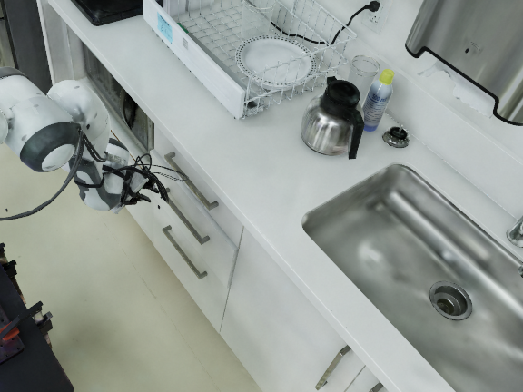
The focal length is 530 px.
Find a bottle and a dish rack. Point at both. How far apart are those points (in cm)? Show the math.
Bottle: pixel (383, 93), depth ≈ 147.1 cm
Dish rack: pixel (227, 88), depth ≈ 147.2 cm
Gap in the image plane ≈ 43.7 cm
Depth gap = 147.2 − 147.1 = 0.1 cm
Distance = √(gap in the image plane² + depth gap²) = √(43.7² + 0.1²) = 43.7 cm
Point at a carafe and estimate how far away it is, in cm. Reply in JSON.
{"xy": [326, 119], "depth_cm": 141.2}
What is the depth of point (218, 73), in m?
1.477
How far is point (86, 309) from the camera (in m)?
1.997
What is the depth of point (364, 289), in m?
1.381
